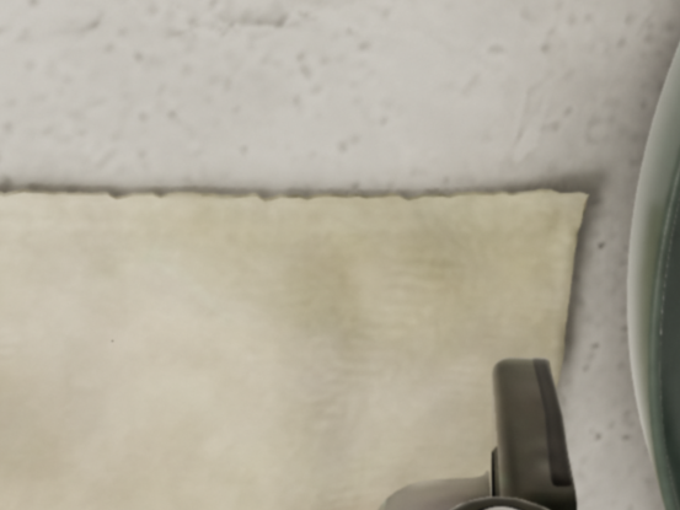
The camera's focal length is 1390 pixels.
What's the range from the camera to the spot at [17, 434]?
0.239 m
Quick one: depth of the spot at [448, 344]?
0.255 m
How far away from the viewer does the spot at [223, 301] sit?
0.237 m
